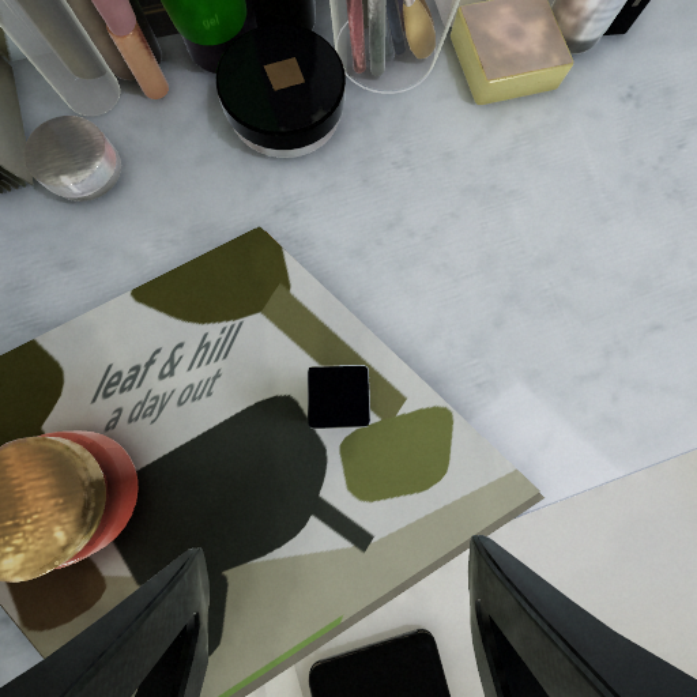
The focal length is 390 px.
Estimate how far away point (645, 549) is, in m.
0.356
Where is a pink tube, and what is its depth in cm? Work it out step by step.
Position in the image: (135, 53)
Edge pixels: (120, 52), (145, 39)
Size in the image = sqrt((145 - 120)**2 + (52 - 39)**2) = 28 px
Physical size ~ 1.7 cm
Depth = focal length * physical size / size in the image = 390 * 1.7 / 28 = 23.7 cm
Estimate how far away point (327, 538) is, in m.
0.192
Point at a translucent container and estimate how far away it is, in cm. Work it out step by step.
Position in the image: (89, 75)
Edge pixels: (38, 69), (84, 29)
Size in the image = sqrt((84 - 38)**2 + (69 - 29)**2) = 61 px
Physical size ~ 3.5 cm
Depth = focal length * physical size / size in the image = 390 * 3.5 / 61 = 22.4 cm
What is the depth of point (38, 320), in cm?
23.5
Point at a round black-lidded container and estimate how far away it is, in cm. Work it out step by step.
Position in the image: (267, 87)
Edge pixels: (280, 24), (280, 157)
Size in the image = 157 - 24 = 133 px
Physical size ~ 8.1 cm
Depth = focal length * physical size / size in the image = 390 * 8.1 / 133 = 23.8 cm
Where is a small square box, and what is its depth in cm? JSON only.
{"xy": [535, 51], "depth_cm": 25.5}
